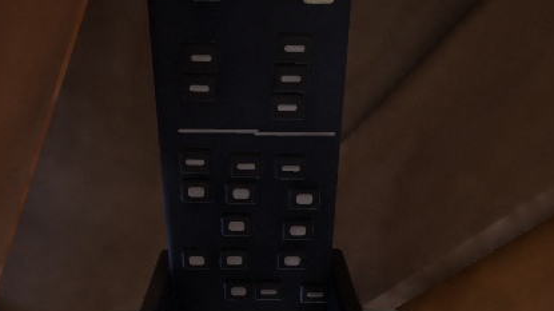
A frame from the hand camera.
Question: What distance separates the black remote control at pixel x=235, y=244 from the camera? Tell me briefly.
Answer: About 130 mm.

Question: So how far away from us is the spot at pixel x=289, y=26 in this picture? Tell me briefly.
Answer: 110 mm.

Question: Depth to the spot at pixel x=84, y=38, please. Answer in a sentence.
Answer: It's roughly 298 mm from the lens.

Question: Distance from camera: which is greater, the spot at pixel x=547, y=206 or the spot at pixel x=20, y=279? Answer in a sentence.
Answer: It would be the spot at pixel x=20, y=279.

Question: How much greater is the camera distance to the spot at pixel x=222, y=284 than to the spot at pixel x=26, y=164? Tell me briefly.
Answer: by 49 mm

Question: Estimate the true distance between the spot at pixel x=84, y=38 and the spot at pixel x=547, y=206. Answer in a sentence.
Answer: It's about 267 mm.

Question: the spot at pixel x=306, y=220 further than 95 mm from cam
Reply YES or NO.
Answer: YES

